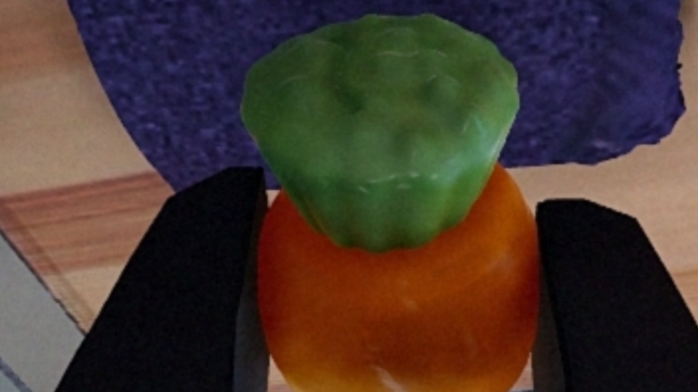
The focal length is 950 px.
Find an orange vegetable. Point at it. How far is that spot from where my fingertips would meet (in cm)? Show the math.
Where the fingertips would meet: pixel (398, 212), depth ≈ 13.1 cm
Orange vegetable: pixel (407, 254), depth ≈ 10.6 cm
Ahead = object depth − fingertip depth = 10.6 − 13.1 = -2.5 cm
Right of the fingertips ≈ 0.1 cm
Down from the fingertips ≈ 0.2 cm
Total distance = √(ahead² + right² + down²) = √((-2.5)² + 0.1² + 0.2²) = 2.5 cm
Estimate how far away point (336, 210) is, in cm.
10.0
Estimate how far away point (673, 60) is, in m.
0.160
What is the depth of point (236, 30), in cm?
15.5
